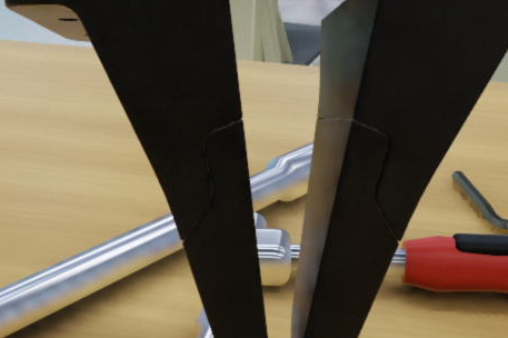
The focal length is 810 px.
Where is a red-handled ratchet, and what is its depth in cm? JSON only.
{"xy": [505, 257], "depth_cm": 29.1}
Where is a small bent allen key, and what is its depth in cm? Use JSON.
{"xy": [485, 209], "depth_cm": 36.0}
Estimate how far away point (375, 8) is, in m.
0.104
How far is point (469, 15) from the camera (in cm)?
10.2
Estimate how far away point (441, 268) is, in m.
0.291
